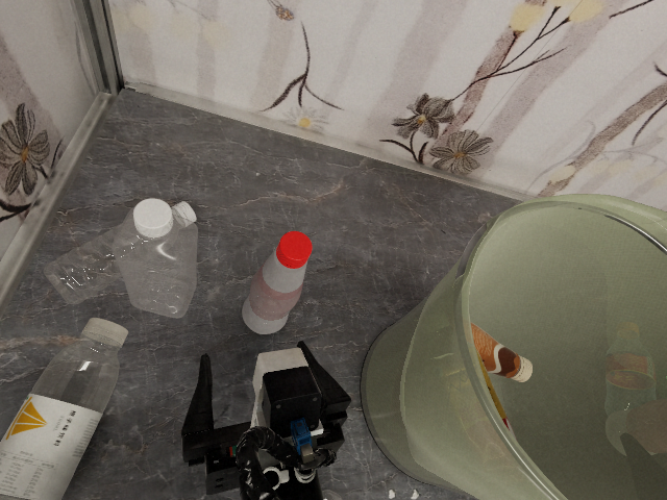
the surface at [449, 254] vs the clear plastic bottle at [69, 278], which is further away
The surface at [449, 254]
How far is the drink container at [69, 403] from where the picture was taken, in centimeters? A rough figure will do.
Approx. 37 centimetres
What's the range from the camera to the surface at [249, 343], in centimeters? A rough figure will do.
Approx. 50 centimetres
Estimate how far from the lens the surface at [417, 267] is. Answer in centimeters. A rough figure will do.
Approx. 63 centimetres
